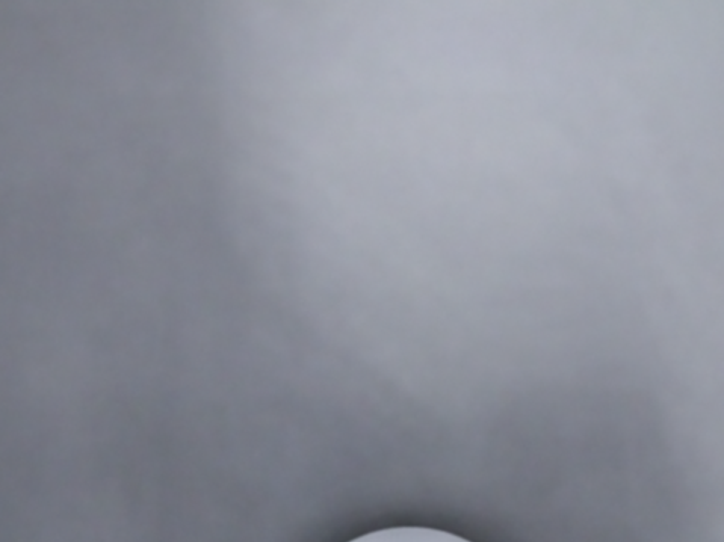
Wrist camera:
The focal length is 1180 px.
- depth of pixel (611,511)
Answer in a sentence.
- The depth is 14.1 cm.
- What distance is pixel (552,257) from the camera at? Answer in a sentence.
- Pixel (552,257) sits about 14.2 cm away.
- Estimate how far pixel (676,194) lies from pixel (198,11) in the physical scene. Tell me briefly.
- Best guess: 6.2 cm.
